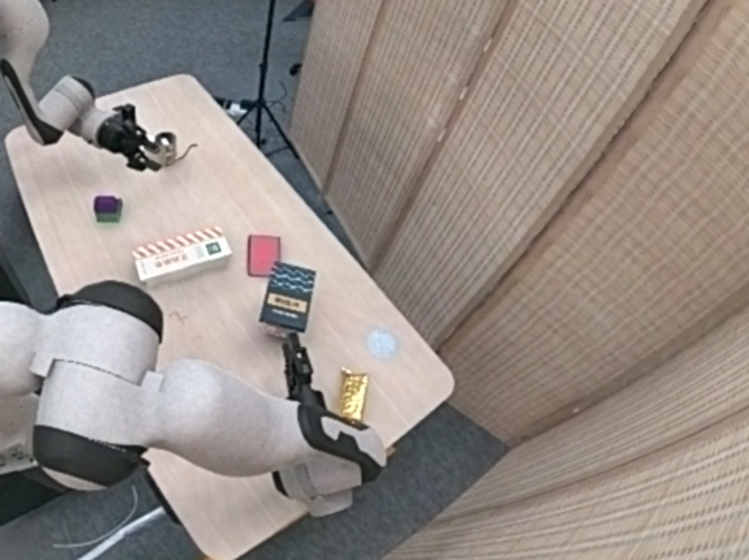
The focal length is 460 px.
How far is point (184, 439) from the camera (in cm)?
39.7
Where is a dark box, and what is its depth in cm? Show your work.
Location: (298, 291)
Endpoints: (266, 291), (311, 302)
Apparent span = sqrt((311 - 266)^2 + (302 - 291)^2) = 46 px
Actual span: about 9.6 cm
Depth = focal length * actual span / apparent span = 460 * 9.6 / 46 = 96.0 cm
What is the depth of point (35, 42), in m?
0.693
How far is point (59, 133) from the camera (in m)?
0.883
